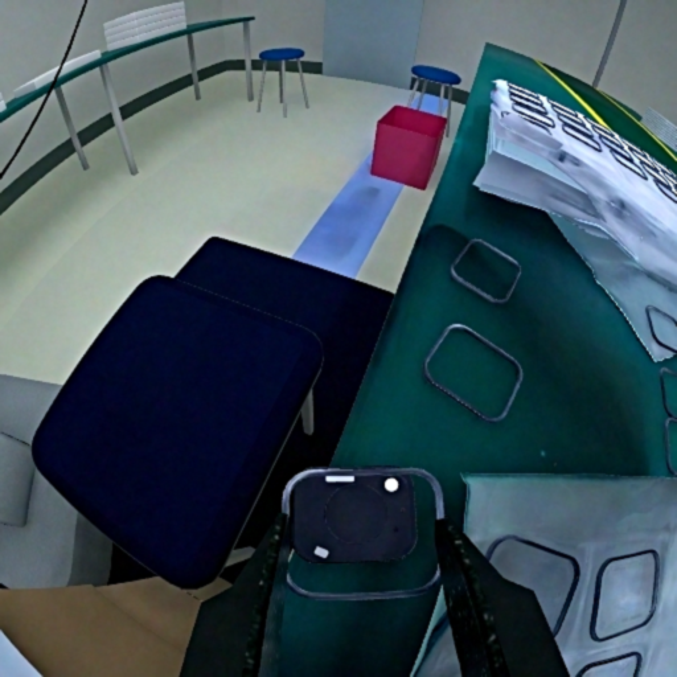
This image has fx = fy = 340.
Camera distance of the dark frame ring at pixel (405, 472)? Answer in centimeters. Answer in JSON.
=> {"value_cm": 8.5}
distance from camera to pixel (626, 247)? Answer in centimeters. Answer in JSON.
=> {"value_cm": 19.2}
Camera distance of pixel (630, 536)? Answer in centimeters. Answer in JSON.
=> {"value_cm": 8.3}
Compute the depth difference, pixel (111, 614) minus pixel (440, 508). Answer in centimeters. Answer in JSON.
=> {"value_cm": 15.7}
distance from camera to pixel (628, 225)? Answer in centimeters. Answer in JSON.
=> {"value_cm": 18.8}
Given 5 centimeters, is pixel (312, 481) nearer the camera than that? Answer in JSON.
=> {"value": false}
Quick check: how far is pixel (111, 614) from pixel (630, 536)? Answer in centimeters. Answer in JSON.
=> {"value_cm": 48.5}
Pixel (669, 504) — depth? Answer in centimeters. Answer in JSON.
=> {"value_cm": 8.3}
